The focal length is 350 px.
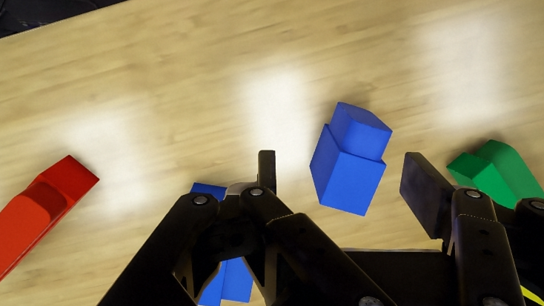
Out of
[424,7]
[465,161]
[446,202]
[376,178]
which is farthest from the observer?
[465,161]

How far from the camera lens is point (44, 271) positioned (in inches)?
12.64

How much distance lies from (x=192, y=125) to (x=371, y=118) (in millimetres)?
136

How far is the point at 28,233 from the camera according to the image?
0.780ft

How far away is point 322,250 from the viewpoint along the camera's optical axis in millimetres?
87

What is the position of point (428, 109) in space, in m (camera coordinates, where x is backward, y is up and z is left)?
(-0.268, 0.035, -0.122)

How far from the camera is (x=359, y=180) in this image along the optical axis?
219mm

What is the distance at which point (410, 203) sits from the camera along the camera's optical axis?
157mm

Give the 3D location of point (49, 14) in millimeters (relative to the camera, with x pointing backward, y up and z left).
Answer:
(-960, 397, 635)

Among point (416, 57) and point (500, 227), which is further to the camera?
point (416, 57)

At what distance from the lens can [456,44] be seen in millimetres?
250

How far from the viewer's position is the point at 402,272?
8.9 centimetres

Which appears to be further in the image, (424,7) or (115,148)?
(115,148)

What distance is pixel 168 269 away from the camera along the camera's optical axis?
8.5 cm

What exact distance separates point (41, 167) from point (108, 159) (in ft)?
0.18

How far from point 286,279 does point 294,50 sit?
0.617 feet
